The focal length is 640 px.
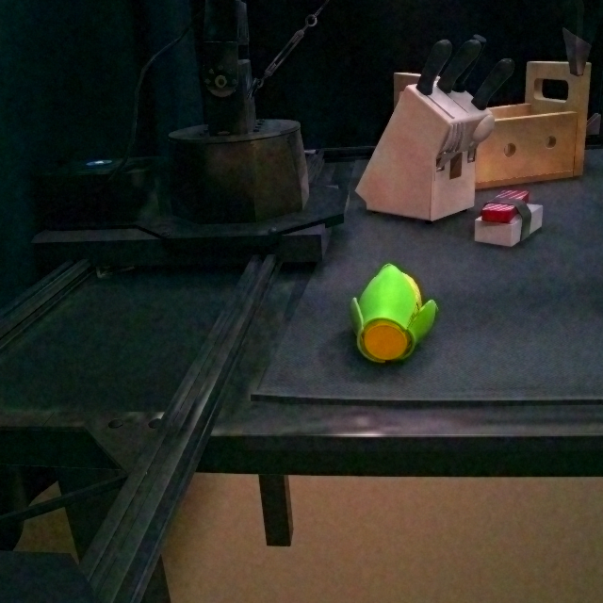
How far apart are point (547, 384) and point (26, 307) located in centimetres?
36.2

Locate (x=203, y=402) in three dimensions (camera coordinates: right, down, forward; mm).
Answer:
(-51, 52, 329)

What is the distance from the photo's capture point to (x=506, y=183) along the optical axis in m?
0.79

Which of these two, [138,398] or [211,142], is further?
[211,142]

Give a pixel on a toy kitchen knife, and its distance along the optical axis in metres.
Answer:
[451, 71], 0.619 metres

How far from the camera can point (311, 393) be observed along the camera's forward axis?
36.6cm

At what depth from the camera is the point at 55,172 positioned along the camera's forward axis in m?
0.61

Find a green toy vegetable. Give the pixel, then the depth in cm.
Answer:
[391,307], 37.8 cm

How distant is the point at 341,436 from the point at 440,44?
0.41 metres

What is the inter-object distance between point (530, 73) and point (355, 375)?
64.9 cm

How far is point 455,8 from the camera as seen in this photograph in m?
0.93

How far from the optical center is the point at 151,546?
0.844 feet

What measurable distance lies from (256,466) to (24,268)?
308 mm

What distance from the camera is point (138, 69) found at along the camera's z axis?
0.75 meters

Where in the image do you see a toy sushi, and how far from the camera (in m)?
(530, 213), 0.588 m

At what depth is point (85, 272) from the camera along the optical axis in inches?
22.63

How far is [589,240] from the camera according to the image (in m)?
0.58

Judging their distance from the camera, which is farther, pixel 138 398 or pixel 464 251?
pixel 464 251

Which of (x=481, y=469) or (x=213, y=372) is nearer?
(x=481, y=469)

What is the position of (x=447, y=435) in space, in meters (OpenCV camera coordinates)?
(0.073, 0.067, 0.321)
